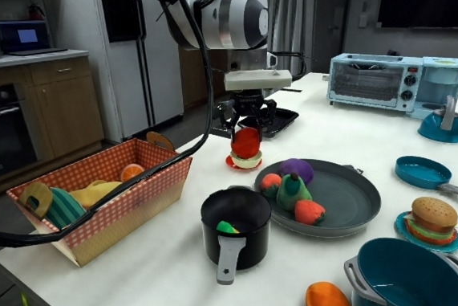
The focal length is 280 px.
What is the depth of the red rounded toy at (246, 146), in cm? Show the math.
Physical size ≈ 7.4 cm
Opposite edges: (241, 129), (250, 158)
Apparent size = √((250 - 241)² + (158 - 129)²) = 30 px
Distance = focal length · physical size / apparent size = 280 · 7.4 / 30 = 69.1 cm
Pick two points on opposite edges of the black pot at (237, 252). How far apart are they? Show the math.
Physical size ≈ 14.6 cm
Opposite edges: (233, 184), (242, 270)
Apparent size = √((242 - 233)² + (270 - 184)²) = 86 px
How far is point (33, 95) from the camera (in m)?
1.945
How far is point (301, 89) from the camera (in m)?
1.493
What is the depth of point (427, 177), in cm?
67.3
